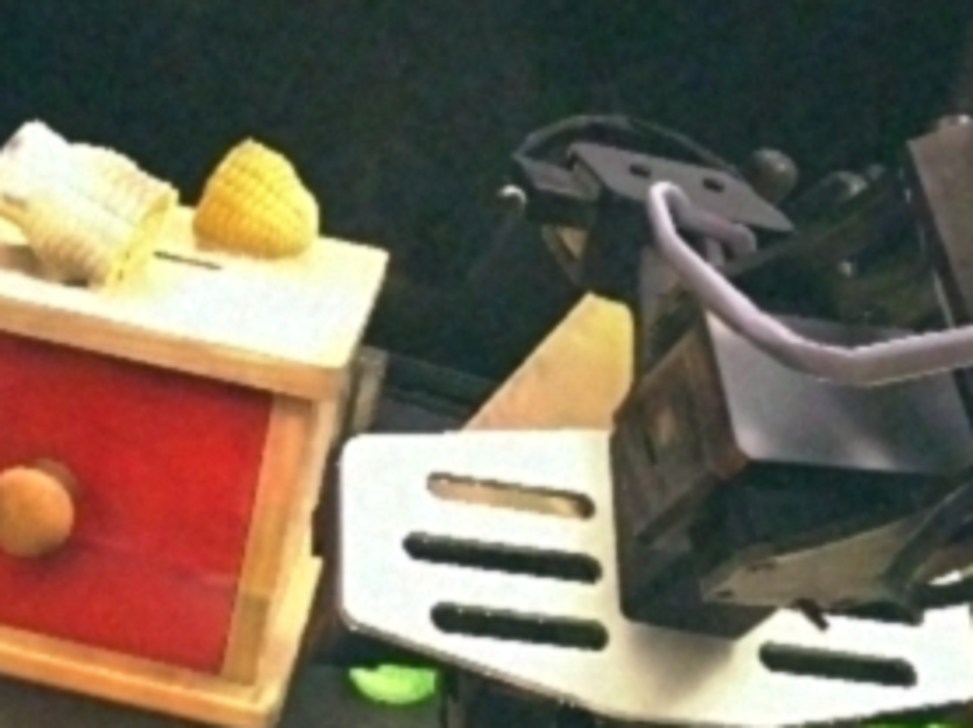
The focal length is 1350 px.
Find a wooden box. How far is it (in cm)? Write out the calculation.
Position in the image: (169, 488)
Endpoints: (0, 675), (84, 280)
Span in the image = √((84 − 0)² + (675 − 280)²) = 404 px
True span ≈ 11.4 cm
Depth = focal length × true span / span in the image = 1350 × 11.4 / 404 = 38.1 cm
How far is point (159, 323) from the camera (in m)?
0.349
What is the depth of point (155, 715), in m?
0.377
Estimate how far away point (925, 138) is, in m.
0.200
